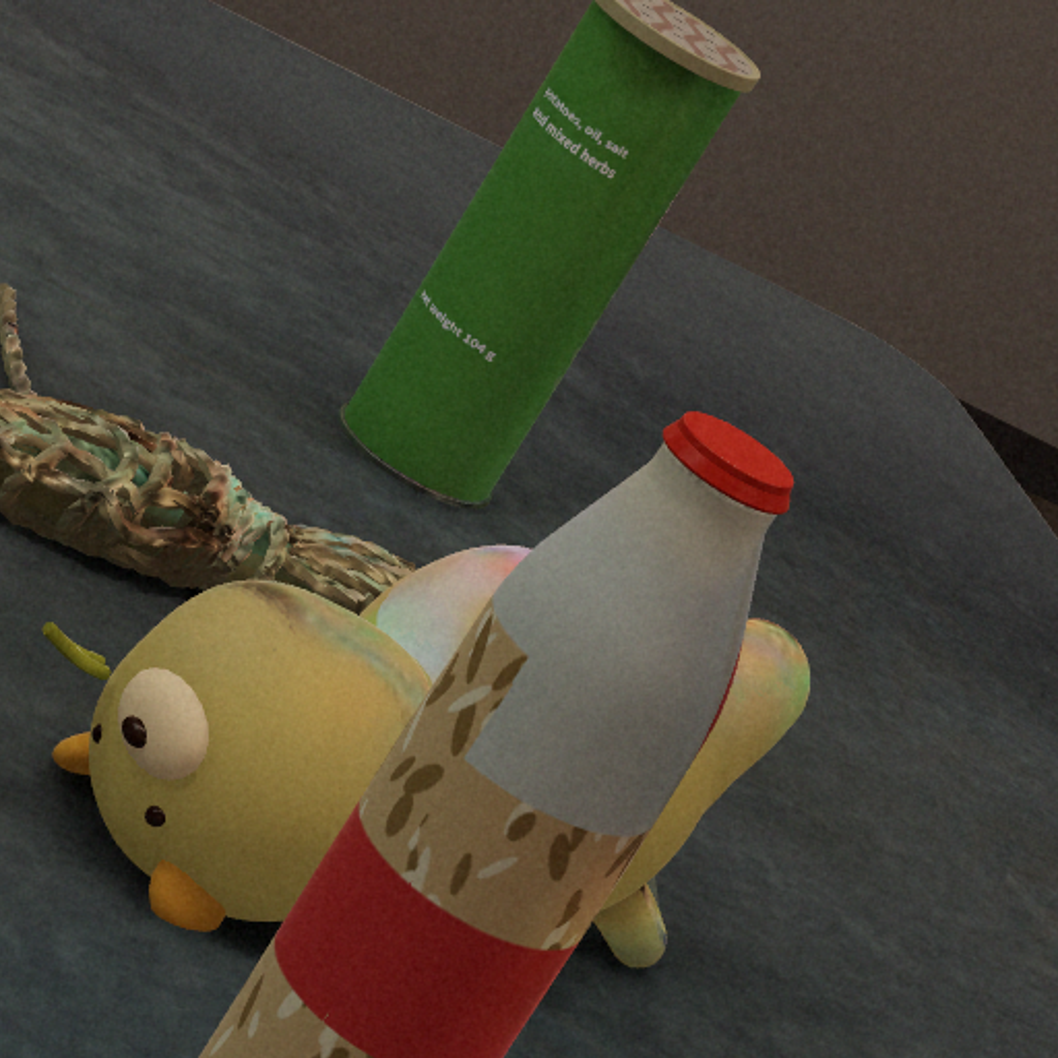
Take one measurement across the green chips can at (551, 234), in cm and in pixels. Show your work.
Real size ≈ 18.7 cm
Opposite edges: (399, 481), (662, 54)
Apparent size = √((662 − 399)² + (481 − 54)²) = 501 px
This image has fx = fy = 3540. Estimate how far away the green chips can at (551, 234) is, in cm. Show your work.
Distance from the camera = focal length × real size ÷ apparent size = 3540 × 18.7 ÷ 501 = 132.1 cm
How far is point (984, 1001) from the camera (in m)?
1.198
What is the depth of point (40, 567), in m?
1.077
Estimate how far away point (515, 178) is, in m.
1.289
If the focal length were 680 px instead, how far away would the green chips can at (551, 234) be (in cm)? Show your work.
Distance from the camera = focal length × real size ÷ apparent size = 680 × 18.7 ÷ 501 = 25.4 cm
